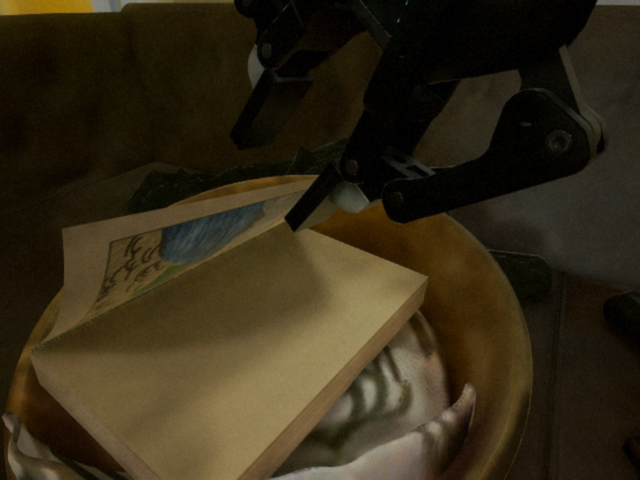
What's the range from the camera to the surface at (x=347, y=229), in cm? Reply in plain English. 36.3 cm or so.
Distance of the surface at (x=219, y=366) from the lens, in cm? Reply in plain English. Approximately 20.7 cm.
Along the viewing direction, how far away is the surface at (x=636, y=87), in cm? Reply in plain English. The depth is 50.7 cm.
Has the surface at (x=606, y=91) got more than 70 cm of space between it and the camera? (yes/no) No.
